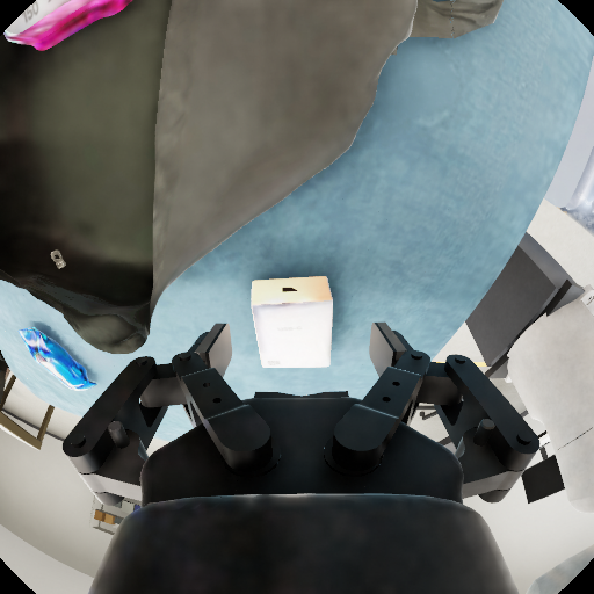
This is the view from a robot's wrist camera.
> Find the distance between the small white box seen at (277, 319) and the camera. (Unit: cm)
18.0
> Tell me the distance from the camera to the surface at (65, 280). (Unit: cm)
15.0
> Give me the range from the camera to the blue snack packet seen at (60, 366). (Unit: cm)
23.9
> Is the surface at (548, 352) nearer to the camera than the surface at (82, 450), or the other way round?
surface at (82, 450)
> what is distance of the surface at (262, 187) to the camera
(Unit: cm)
12.0
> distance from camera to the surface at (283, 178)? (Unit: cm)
11.5
